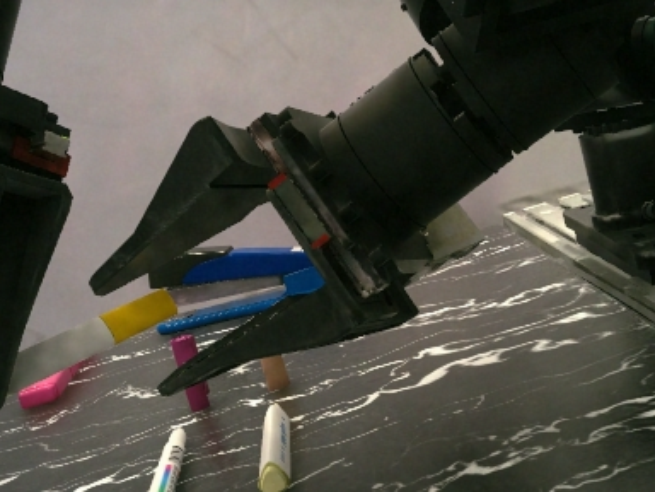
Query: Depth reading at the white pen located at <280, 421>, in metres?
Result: 0.533 m
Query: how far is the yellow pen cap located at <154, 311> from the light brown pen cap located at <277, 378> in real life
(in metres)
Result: 0.193 m
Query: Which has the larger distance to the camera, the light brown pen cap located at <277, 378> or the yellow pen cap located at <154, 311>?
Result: the light brown pen cap
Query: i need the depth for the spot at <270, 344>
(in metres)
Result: 0.420 m
